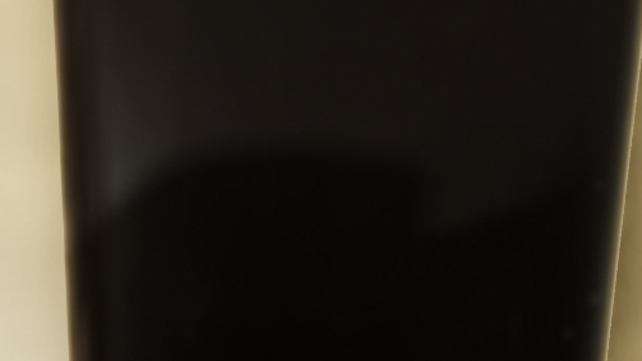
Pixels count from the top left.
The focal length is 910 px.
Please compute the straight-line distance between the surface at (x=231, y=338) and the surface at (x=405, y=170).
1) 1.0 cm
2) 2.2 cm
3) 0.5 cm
2

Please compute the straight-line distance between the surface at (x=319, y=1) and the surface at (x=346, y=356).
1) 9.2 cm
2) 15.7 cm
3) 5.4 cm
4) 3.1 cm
4

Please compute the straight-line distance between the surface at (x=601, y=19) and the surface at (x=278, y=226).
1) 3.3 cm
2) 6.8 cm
1

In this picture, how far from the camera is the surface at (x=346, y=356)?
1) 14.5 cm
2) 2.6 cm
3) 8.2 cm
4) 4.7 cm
3

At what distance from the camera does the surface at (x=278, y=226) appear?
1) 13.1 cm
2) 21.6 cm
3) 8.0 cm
3

